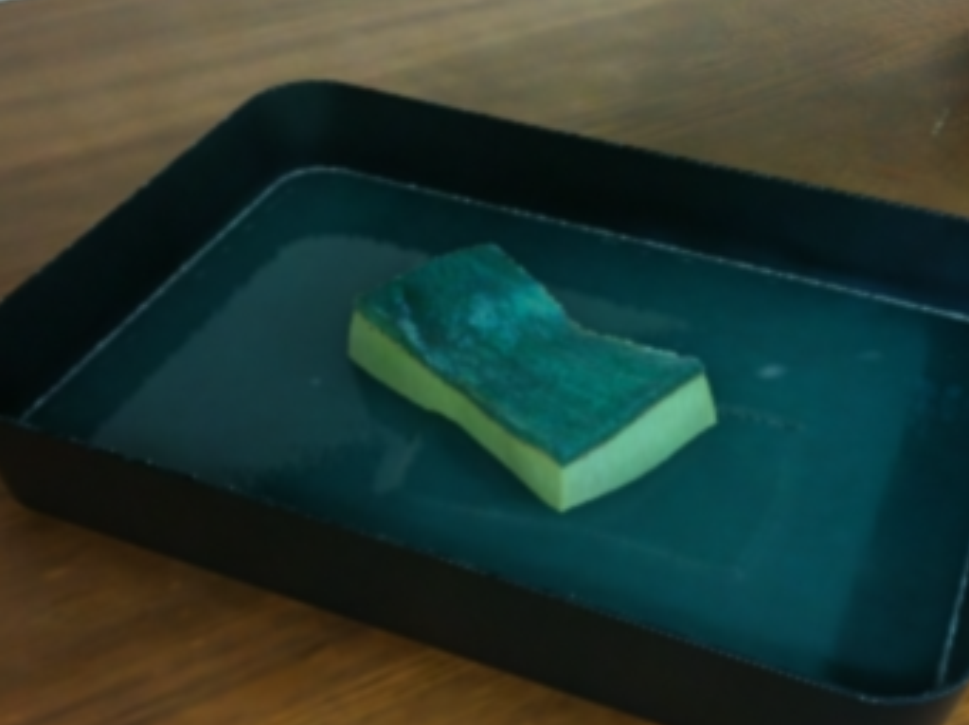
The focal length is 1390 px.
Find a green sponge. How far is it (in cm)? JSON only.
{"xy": [564, 402], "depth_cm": 36.6}
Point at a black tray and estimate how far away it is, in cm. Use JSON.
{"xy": [677, 604], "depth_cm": 33.7}
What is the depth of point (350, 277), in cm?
44.1
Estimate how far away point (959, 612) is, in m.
0.333
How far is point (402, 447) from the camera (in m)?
0.379
